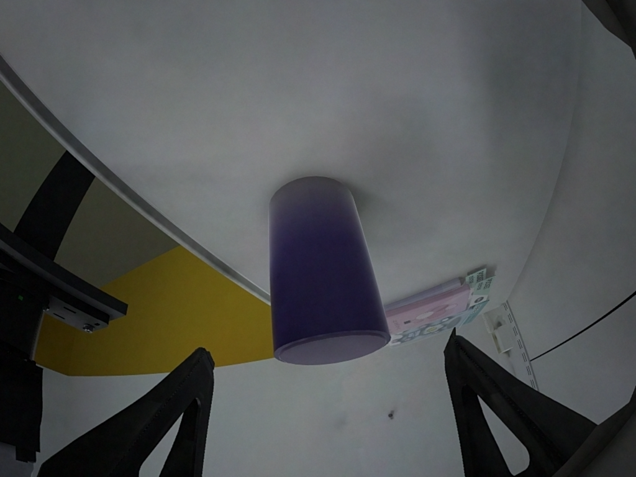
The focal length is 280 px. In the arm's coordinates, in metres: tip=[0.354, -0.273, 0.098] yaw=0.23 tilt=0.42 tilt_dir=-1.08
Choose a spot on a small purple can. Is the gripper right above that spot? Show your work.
Small purple can: pixel (336, 286)
Where the gripper would land: (327, 342)
Offset right in the picture ≈ 0.006 m
Offset up in the picture ≈ 0.008 m
Picture right, in the arm's axes = (cos(yaw), sin(yaw)) = (cos(0.23), sin(0.23)) = (0.974, 0.228)
Picture up, in the arm's axes = (-sin(yaw), cos(yaw)) = (-0.228, 0.974)
Move = offset right × picture right + offset up × picture up = 0.006 × (0.974, 0.228) + 0.008 × (-0.228, 0.974) = (0.004, 0.009) m
Target = tip + move = (0.354, -0.273) + (0.004, 0.009) = (0.358, -0.264) m
Length of the move = √(0.004² + 0.009²) = 0.010 m
Lined up (within 0.02 m)? 0.010 < 0.02, so yes
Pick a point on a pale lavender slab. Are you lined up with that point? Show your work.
Pale lavender slab: pixel (450, 287)
Where the gripper would land: (327, 342)
Offset right in the picture ≈ 0.144 m
Offset up in the picture ≈ -0.148 m, ignoring height (the point only appears above the landing spot because of the viewpoint)
Picture right, in the arm's axes = (cos(yaw), sin(yaw)) = (cos(0.23), sin(0.23)) = (0.974, 0.228)
Picture up, in the arm's axes = (-sin(yaw), cos(yaw)) = (-0.228, 0.974)
Move = offset right × picture right + offset up × picture up = 0.144 × (0.974, 0.228) + (-0.148) × (-0.228, 0.974) = (0.174, -0.111) m
Target = tip + move = (0.354, -0.273) + (0.174, -0.111) = (0.528, -0.384) m
Length of the move = √(0.174² + (-0.111)²) = 0.206 m
Lined up (within 0.02 m)? 0.206 ≥ 0.02, so no
